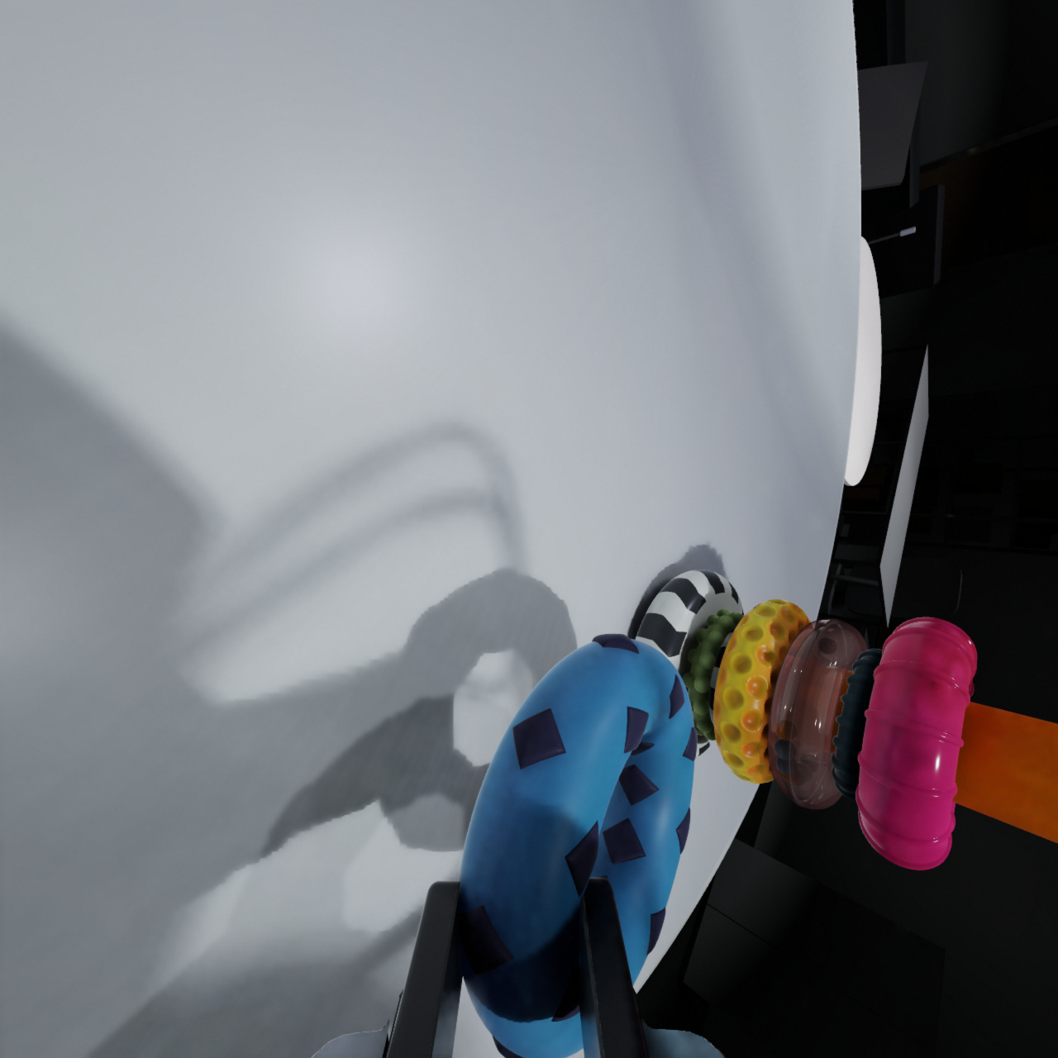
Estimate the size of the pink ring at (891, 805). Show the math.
True size: about 9.2 cm
Opposite edges: (896, 864), (931, 617)
Apparent size = sqrt((931 - 896)^2 + (864 - 617)^2) = 249 px
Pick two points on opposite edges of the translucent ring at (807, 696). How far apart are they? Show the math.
True size: about 7.9 cm
Opposite edges: (796, 805), (829, 618)
Apparent size = sqrt((829 - 796)^2 + (805 - 618)^2) = 190 px
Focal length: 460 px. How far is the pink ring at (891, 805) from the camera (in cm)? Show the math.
Distance = focal length * true size / apparent size = 460 * 9.2 / 249 = 17.0 cm
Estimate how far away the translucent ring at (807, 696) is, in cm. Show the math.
Distance = focal length * true size / apparent size = 460 * 7.9 / 190 = 19.1 cm
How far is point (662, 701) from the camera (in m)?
0.119
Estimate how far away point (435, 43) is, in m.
0.139
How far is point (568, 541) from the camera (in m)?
0.198
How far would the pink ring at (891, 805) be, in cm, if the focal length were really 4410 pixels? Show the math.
Distance = focal length * true size / apparent size = 4410 * 9.2 / 249 = 162.9 cm
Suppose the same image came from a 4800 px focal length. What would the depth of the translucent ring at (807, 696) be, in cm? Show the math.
Distance = focal length * true size / apparent size = 4800 * 7.9 / 190 = 199.6 cm
